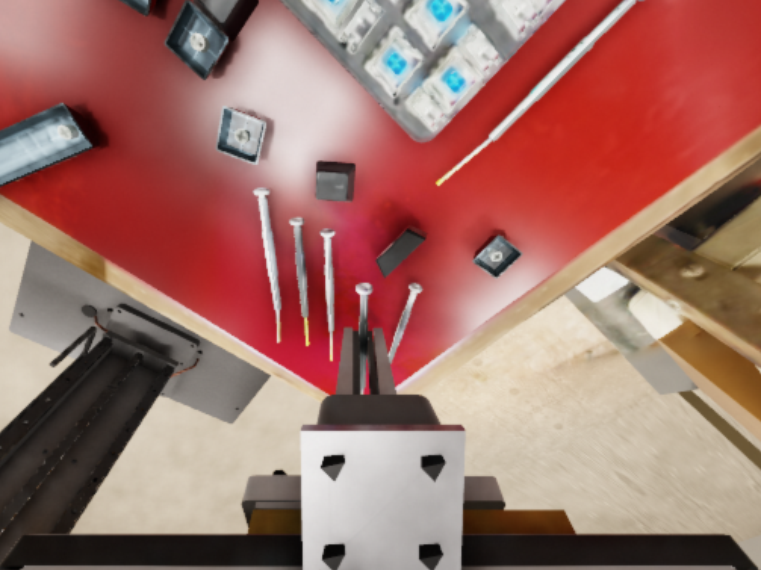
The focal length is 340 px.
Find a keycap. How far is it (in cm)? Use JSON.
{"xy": [201, 38], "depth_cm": 12.4}
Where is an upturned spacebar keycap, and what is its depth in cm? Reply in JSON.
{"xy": [62, 138], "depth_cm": 14.4}
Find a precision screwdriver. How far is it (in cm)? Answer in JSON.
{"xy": [300, 269], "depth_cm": 17.5}
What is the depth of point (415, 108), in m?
0.125
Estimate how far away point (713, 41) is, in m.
0.131
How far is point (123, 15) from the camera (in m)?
0.127
